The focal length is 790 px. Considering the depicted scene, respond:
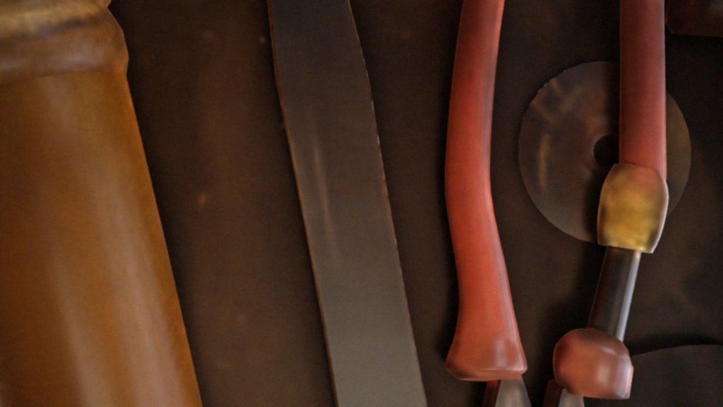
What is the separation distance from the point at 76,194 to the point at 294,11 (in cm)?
8.0

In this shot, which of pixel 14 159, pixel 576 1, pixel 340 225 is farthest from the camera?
pixel 576 1

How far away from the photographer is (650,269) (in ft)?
0.780

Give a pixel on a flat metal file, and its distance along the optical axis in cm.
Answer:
[390, 372], 21.7 cm

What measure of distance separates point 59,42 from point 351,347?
0.106 m

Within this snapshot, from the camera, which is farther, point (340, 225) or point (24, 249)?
point (340, 225)

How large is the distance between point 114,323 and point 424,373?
9.4 cm

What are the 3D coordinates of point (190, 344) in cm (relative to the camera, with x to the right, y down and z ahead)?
(-4.7, 3.9, 21.7)

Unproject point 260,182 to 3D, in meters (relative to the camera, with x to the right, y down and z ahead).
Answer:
(-0.028, -0.006, 0.221)

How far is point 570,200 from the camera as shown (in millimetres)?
231

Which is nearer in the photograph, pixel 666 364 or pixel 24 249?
pixel 24 249

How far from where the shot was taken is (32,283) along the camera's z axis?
16.4 centimetres

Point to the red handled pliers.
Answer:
(605, 355)

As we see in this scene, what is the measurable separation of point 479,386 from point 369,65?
0.320 ft

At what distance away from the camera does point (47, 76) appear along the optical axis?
164 mm

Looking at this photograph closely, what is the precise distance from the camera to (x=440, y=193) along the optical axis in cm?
22.9

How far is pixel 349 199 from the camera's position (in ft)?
0.705

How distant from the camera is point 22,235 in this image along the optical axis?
163 mm

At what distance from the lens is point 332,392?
223mm
